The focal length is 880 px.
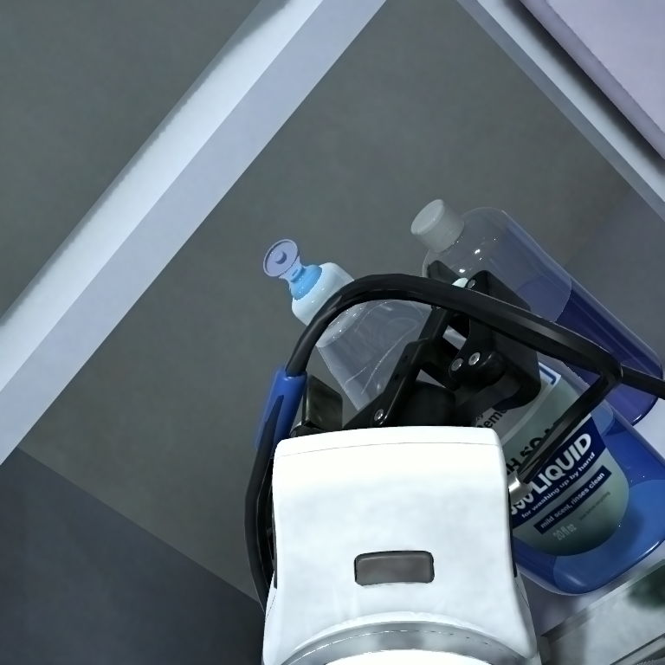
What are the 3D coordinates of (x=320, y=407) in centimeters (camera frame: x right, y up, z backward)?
(-0.6, -3.7, -43.5)

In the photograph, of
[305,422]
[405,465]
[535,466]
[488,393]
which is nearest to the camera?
[405,465]

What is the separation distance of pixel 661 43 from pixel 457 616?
0.233 metres

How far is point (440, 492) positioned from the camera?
0.761ft

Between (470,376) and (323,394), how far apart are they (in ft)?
0.440

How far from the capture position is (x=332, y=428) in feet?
1.410

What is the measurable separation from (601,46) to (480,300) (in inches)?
5.40

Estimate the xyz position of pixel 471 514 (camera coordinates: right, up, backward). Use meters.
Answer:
(0.037, -0.049, -0.234)

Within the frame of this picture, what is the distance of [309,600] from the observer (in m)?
0.243

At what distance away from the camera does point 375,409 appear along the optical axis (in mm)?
357

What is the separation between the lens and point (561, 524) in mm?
456

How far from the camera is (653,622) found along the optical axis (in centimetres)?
29.2

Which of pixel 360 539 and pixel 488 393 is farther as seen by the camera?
pixel 488 393

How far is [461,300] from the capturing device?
0.266 meters

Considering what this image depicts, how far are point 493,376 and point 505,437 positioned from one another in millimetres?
123

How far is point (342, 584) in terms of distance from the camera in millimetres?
241

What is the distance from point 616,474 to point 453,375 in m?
0.165

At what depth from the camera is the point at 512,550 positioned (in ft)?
0.792

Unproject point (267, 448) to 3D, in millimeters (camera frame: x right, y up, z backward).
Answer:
(-25, -45, -339)

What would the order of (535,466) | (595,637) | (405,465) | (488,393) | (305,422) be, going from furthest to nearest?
1. (305,422)
2. (488,393)
3. (595,637)
4. (535,466)
5. (405,465)

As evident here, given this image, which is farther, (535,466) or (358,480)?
(535,466)
